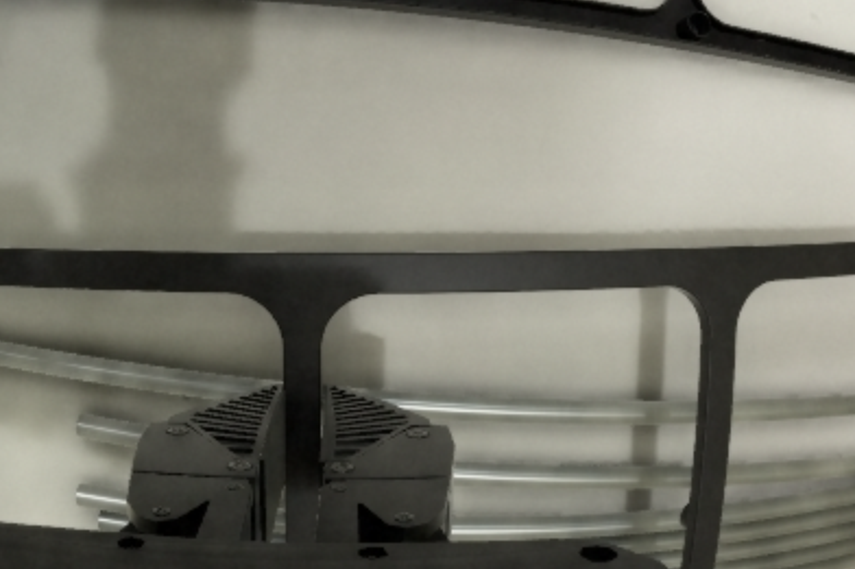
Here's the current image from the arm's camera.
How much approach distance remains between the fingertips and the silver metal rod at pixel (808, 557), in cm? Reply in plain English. For the fingertips to be even with the silver metal rod at pixel (808, 557), the arm must advance 3.3 cm.
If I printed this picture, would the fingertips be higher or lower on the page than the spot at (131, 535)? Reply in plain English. The fingertips are higher in the picture.
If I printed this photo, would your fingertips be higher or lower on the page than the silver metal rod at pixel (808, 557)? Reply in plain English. In the photo, the fingertips appear higher than the silver metal rod at pixel (808, 557).
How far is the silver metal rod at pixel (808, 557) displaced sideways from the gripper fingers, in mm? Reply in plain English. The lateral move that lines the hand up with the silver metal rod at pixel (808, 557) is 215 mm right.
